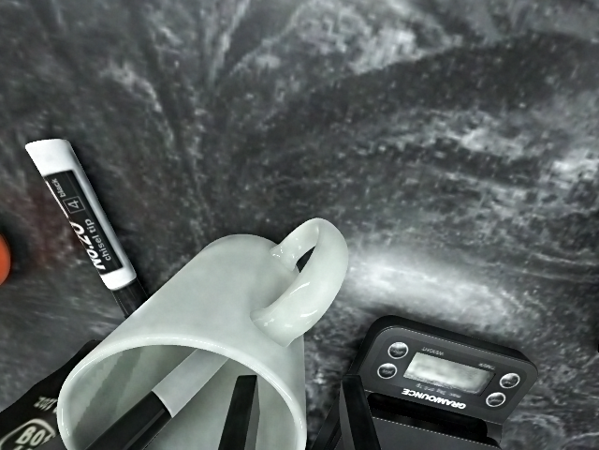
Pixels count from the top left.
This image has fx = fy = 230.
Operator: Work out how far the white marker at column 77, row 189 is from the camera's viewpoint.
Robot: The white marker at column 77, row 189 sits about 13.7 cm away.
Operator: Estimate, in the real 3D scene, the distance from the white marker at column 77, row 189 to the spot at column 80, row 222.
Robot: Estimated: 1.9 cm.
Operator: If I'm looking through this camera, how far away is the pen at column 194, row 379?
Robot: That's 9.8 cm.
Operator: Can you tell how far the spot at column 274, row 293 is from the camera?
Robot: The camera is 10.6 cm from the spot at column 274, row 293.
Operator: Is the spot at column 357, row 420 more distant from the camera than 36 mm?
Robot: Yes
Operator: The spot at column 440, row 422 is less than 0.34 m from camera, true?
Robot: Yes
